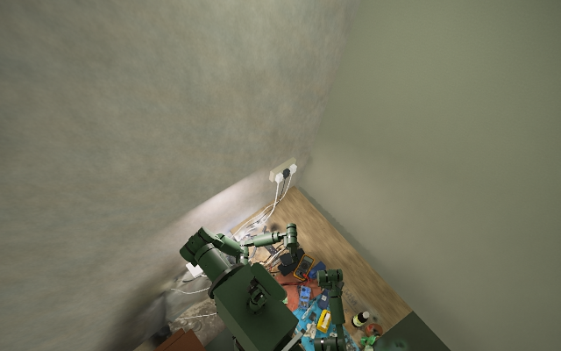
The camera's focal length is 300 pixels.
Operator: What's the range from the camera to the blue mat at pixel <300, 313> (m)?
Robot: 1.67
Operator: the depth at the yellow tape dispenser at pixel <326, 318> (m)?
Robot: 1.61
Operator: Farther one, the yellow digital multimeter at pixel <308, 262> or point <259, 286>?
Robot: yellow digital multimeter at pixel <308, 262>
